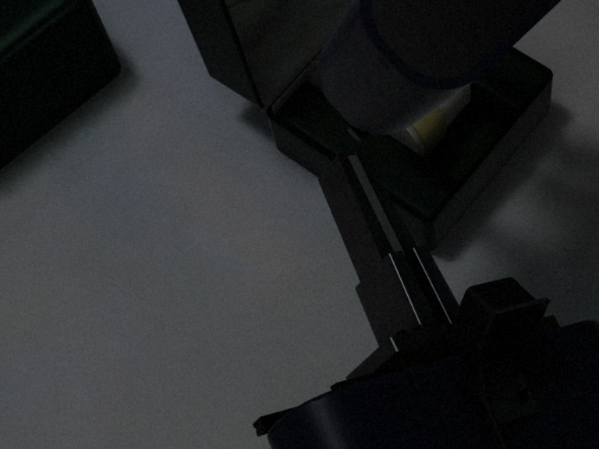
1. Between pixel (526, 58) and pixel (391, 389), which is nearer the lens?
Pixel (391, 389) is closer to the camera.
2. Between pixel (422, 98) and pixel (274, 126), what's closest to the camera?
Pixel (422, 98) is closest.
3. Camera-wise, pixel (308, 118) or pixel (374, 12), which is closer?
pixel (374, 12)
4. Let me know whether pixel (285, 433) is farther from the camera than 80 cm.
Nope.
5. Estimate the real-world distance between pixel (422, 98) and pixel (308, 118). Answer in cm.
24.0 cm
